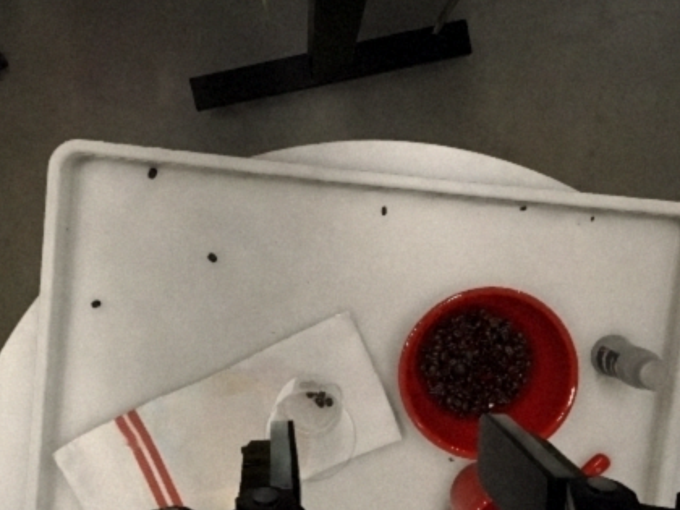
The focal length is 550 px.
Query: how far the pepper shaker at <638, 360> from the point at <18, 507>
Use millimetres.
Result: 646 mm
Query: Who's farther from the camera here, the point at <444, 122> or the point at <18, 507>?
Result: the point at <444, 122>
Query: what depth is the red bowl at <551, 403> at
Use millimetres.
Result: 543 mm
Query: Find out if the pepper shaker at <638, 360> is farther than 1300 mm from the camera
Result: no
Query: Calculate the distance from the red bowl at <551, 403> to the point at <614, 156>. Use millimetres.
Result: 955 mm
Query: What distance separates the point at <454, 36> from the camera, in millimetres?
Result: 1214 mm
